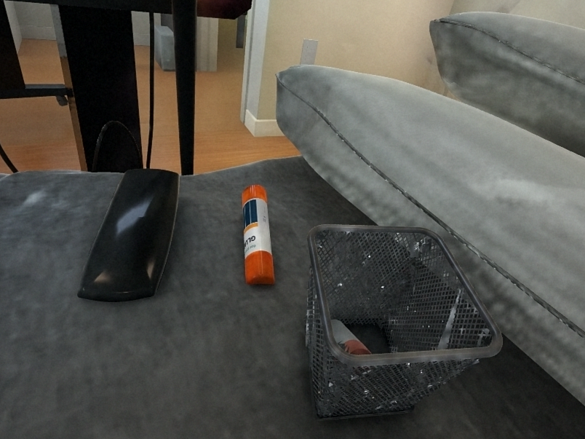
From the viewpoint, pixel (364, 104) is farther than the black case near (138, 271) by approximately 5 centimeters.
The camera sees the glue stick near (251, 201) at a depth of 36 centimeters.
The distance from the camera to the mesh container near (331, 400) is 21 centimeters.
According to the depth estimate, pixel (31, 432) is 22 centimeters from the camera.
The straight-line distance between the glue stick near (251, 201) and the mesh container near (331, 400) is 21 centimeters.
